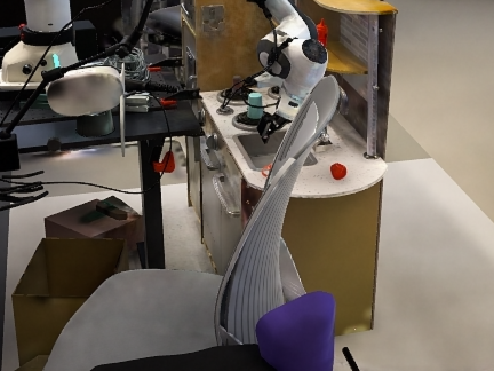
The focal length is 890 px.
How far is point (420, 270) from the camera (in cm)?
294.8
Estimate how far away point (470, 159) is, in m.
3.76
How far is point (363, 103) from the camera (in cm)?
252.5
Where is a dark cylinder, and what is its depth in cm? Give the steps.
Location: (102, 125)
Edge pixels: (75, 128), (113, 122)
Size in pixels = sqrt((113 - 75)**2 + (128 - 122)**2) = 38 px
Actual size ~ 9.2 cm
Depth = focal length * actual size / size in pixels = 890 * 9.2 / 38 = 215.5 cm
